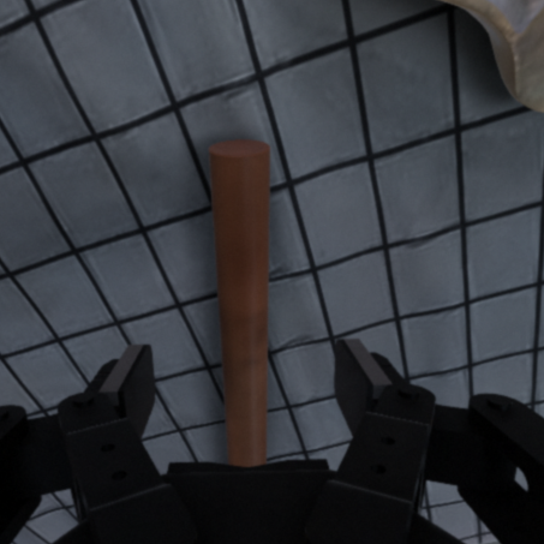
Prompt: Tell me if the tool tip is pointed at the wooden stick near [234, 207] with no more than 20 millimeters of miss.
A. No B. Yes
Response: A.

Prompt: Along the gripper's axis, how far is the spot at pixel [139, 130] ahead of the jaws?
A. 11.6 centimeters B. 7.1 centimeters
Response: B.

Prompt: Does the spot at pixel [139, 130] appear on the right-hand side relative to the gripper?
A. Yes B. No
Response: B.

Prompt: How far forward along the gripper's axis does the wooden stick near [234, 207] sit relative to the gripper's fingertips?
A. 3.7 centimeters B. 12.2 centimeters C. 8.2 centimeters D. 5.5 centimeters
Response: D.

